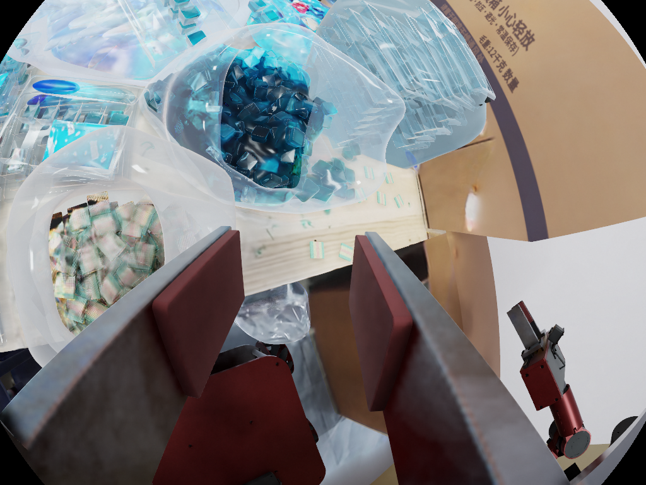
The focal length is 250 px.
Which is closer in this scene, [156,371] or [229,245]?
[156,371]

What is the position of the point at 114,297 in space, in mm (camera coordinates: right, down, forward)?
(-174, 46, 159)

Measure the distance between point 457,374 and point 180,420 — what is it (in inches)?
28.95

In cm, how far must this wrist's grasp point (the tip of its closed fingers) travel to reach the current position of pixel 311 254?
23.9

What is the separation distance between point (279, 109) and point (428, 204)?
0.365 metres

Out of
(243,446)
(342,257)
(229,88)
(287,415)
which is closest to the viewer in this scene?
(229,88)

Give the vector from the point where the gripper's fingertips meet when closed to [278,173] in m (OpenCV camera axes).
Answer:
(-0.037, -0.078, 0.174)

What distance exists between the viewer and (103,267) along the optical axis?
0.160 meters

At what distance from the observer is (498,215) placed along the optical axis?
41.3 centimetres

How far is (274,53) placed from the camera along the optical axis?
0.895 ft

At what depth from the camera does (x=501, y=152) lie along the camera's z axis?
408 millimetres

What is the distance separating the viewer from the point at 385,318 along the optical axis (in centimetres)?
3.7

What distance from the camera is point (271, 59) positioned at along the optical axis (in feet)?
0.879

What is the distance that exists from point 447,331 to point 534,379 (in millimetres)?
379

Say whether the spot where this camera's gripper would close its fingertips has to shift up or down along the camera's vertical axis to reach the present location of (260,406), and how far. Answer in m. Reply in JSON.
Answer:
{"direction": "down", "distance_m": 0.461}

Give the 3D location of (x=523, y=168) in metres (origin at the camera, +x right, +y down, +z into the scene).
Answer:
(0.397, -0.145, 0.378)

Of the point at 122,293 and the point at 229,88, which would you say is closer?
the point at 122,293

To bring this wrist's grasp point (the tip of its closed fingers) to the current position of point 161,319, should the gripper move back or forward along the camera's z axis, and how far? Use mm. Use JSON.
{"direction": "back", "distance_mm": 43}

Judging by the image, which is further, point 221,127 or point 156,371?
point 221,127

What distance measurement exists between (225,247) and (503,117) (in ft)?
1.943

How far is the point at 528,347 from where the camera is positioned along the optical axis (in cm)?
27.9

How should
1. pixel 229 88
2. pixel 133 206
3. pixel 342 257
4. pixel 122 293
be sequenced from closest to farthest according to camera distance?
pixel 122 293 → pixel 133 206 → pixel 229 88 → pixel 342 257

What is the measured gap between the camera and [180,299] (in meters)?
0.037

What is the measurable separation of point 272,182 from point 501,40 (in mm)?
642

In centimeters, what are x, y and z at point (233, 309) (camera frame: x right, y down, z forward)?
(-2.5, 1.9, 6.7)

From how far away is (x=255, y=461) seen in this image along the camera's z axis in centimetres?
54.7

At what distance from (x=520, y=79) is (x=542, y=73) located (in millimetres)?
59
